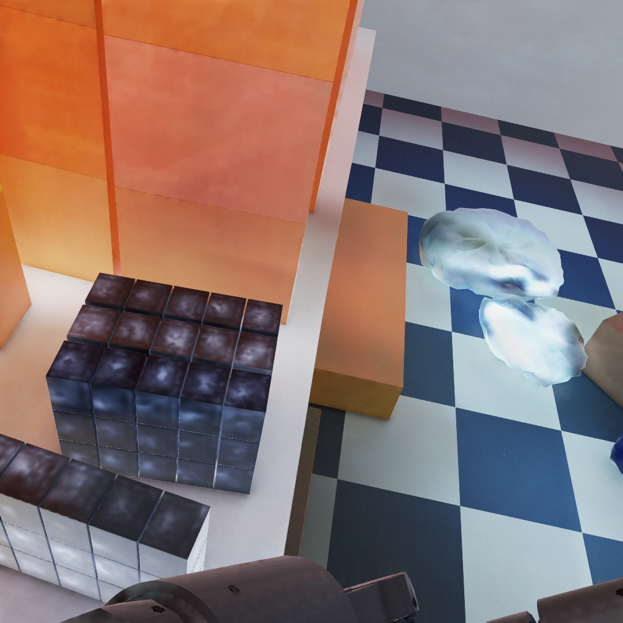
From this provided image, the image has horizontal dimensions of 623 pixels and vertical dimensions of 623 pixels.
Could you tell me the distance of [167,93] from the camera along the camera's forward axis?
0.60 m

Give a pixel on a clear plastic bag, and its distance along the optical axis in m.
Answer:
(458, 245), 2.080 m

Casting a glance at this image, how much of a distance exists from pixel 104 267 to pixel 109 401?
0.30 m

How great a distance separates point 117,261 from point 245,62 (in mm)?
333

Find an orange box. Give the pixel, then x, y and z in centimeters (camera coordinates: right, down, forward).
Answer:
(248,126), at (-6.4, -18.8, 61.3)

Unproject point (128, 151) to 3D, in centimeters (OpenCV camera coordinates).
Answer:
(-19.7, -17.2, 64.5)

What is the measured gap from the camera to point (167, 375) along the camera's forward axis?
1.747 feet

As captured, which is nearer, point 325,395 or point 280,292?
point 280,292

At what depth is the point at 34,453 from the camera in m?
0.46

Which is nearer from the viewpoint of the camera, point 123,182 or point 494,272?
point 123,182

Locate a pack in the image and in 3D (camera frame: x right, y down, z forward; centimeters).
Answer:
(163, 416), at (-13.2, 9.4, 53.7)

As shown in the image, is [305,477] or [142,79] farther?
[305,477]

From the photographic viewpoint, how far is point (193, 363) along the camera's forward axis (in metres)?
0.55

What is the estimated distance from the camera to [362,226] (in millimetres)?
1992

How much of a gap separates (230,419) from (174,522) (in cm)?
11.5

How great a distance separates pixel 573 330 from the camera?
1.82m

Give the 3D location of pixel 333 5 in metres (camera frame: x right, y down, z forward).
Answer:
(0.019, -0.269, 0.528)

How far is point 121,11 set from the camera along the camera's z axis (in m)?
0.55

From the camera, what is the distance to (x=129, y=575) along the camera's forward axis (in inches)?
18.41

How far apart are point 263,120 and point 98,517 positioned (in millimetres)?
397
